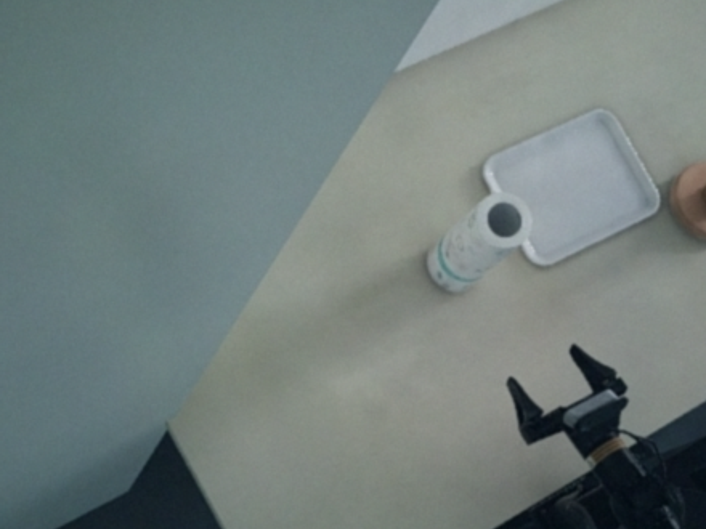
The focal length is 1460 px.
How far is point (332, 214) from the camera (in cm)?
220.5
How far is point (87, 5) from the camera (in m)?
0.601
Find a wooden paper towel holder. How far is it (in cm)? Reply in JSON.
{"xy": [692, 212], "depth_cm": 235.0}
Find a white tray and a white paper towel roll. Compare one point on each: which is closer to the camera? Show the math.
White tray: pixel (575, 202), depth ≈ 231.9 cm
White paper towel roll: pixel (509, 223), depth ≈ 205.3 cm
Depths: 205.3 < 231.9
Closer to the camera: white paper towel roll
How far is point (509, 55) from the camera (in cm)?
236.3
